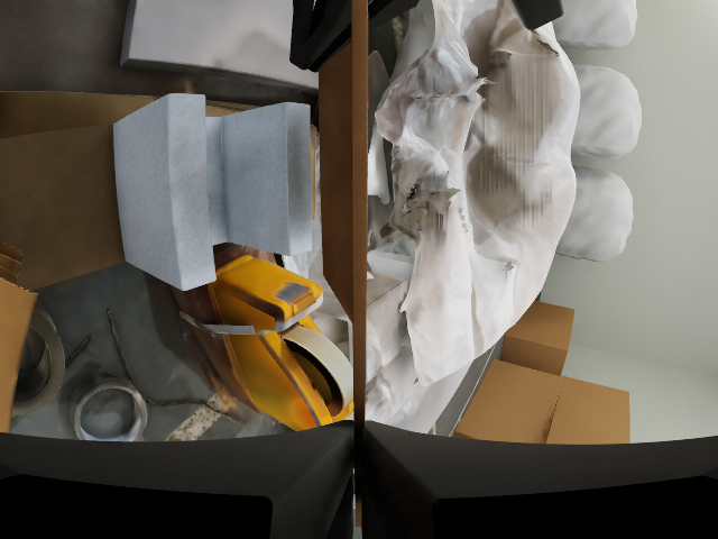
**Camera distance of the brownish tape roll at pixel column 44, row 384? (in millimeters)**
It's roughly 213 mm from the lens.

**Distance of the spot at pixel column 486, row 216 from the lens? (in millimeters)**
The spot at pixel column 486, row 216 sits about 684 mm away.

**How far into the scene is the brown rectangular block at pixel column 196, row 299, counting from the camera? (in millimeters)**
Roughly 329 mm from the viewpoint.

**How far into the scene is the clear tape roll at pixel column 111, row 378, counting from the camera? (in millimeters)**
The depth is 296 mm.

